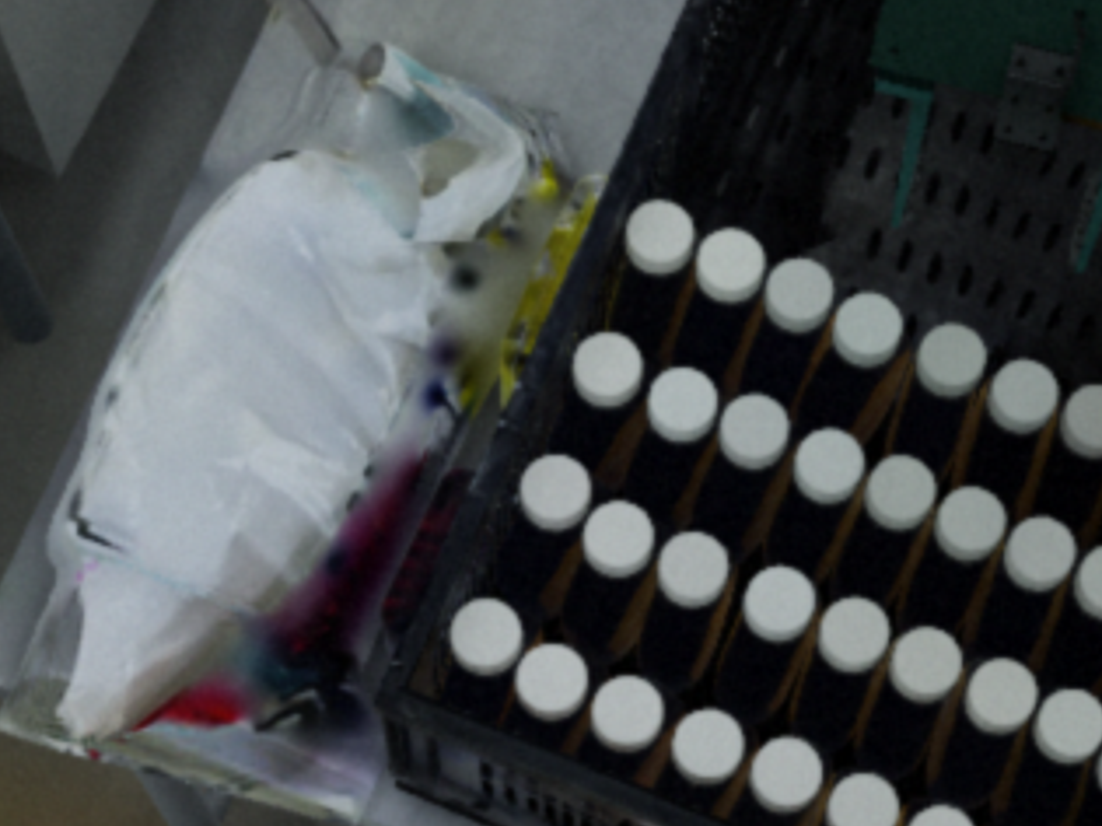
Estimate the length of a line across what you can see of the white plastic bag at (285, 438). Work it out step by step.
Real size ≈ 44.8 cm
Endpoints: (174, 780), (409, 59)
Size in pixels = √((409 − 174)² + (780 − 59)²) = 758 px
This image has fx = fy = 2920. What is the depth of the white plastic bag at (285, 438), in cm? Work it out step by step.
Depth = focal length × real size / size in pixels = 2920 × 44.8 / 758 = 172.6 cm
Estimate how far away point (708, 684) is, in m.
1.70
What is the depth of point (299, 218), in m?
1.63
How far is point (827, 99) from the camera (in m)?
1.82
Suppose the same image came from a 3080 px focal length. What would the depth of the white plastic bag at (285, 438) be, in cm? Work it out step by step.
Depth = focal length × real size / size in pixels = 3080 × 44.8 / 758 = 182.0 cm
